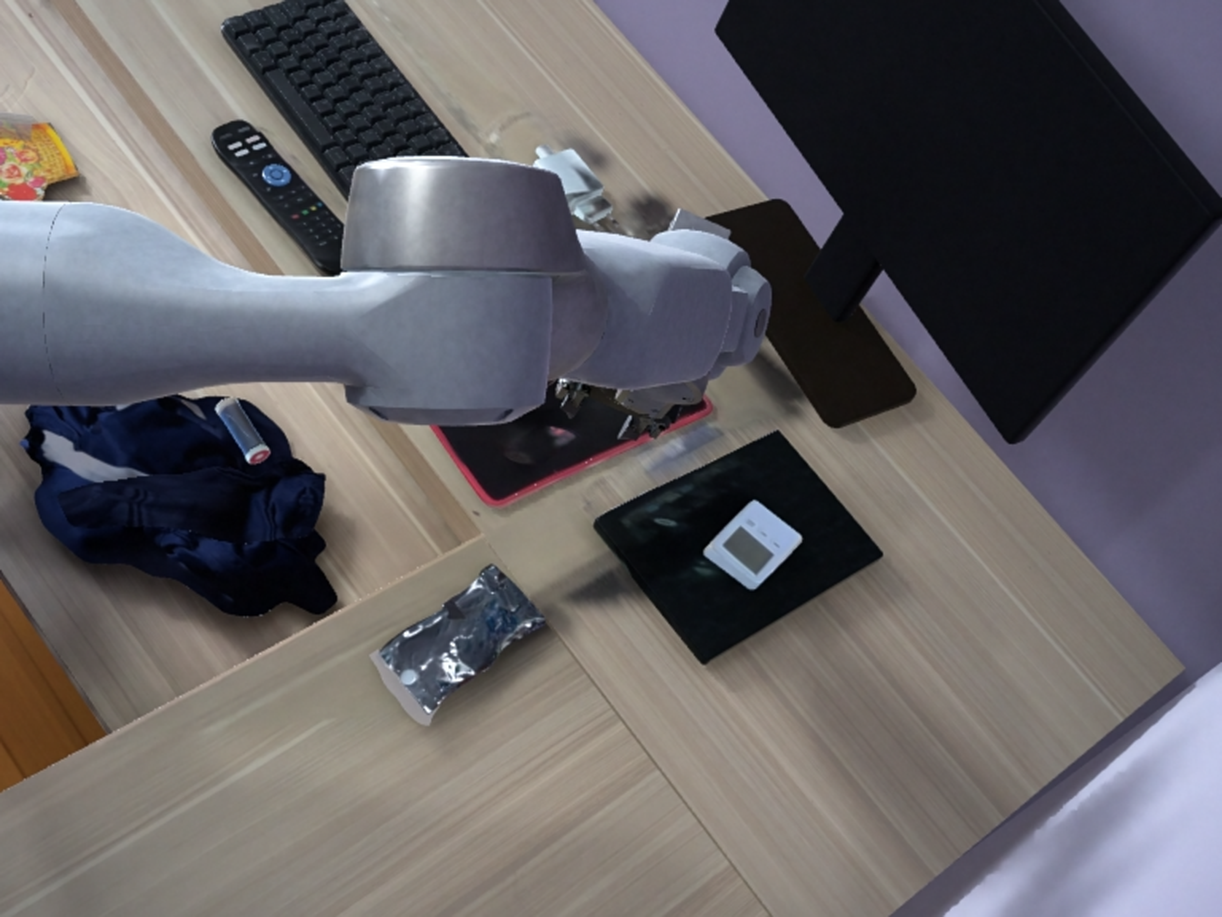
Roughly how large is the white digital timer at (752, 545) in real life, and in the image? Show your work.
Physical size ≈ 5.3 cm
Edge pixels: (729, 522), (775, 568)
Size in the image = sqrt((775 - 729)^2 + (568 - 522)^2) = 65 px
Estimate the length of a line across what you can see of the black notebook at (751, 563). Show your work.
Physical size ≈ 14.9 cm
Edge pixels: (695, 469), (784, 617)
Size in the image = sqrt((784 - 695)^2 + (617 - 469)^2) = 173 px
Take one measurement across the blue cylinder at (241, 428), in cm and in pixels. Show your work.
Physical size ≈ 6.0 cm
Edge pixels: (223, 399), (262, 461)
Size in the image = sqrt((262 - 223)^2 + (461 - 399)^2) = 73 px
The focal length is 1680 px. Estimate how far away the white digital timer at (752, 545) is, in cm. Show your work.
Distance from the camera = focal length * physical size / size in the image = 1680 * 5.3 / 65 = 137.0 cm
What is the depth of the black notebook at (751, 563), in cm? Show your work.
Distance from the camera = focal length * physical size / size in the image = 1680 * 14.9 / 173 = 144.7 cm
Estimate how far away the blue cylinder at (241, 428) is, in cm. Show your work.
Distance from the camera = focal length * physical size / size in the image = 1680 * 6.0 / 73 = 138.1 cm
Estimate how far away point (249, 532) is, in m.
1.353
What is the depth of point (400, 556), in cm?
140.5
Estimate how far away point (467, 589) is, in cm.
130.2
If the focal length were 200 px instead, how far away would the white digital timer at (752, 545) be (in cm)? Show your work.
Distance from the camera = focal length * physical size / size in the image = 200 * 5.3 / 65 = 16.3 cm
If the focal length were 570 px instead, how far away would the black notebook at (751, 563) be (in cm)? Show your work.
Distance from the camera = focal length * physical size / size in the image = 570 * 14.9 / 173 = 49.1 cm
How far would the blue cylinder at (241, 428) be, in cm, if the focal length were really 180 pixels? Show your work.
Distance from the camera = focal length * physical size / size in the image = 180 * 6.0 / 73 = 14.8 cm
